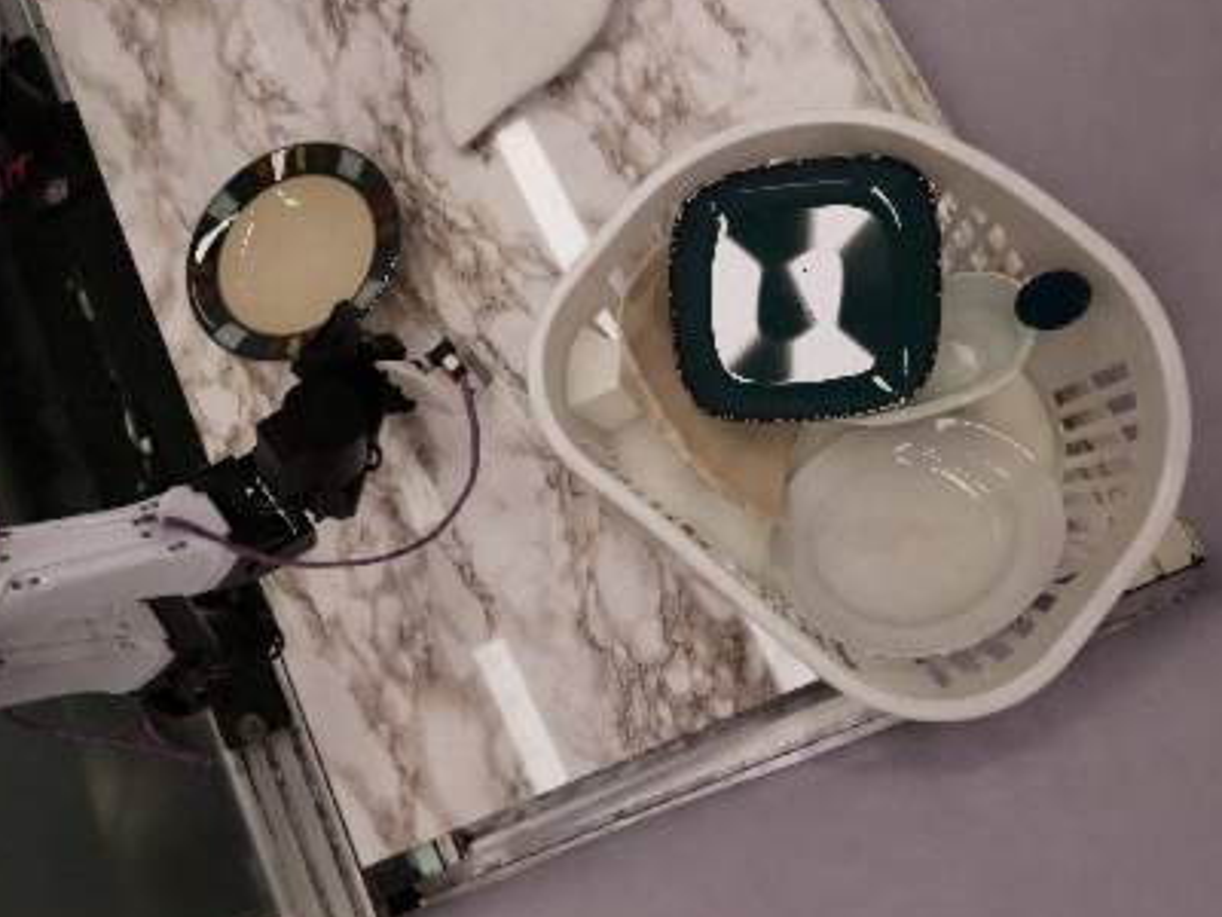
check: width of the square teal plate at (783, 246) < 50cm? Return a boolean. true
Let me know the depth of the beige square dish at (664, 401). 59.2cm
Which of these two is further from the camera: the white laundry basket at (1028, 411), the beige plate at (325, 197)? the beige plate
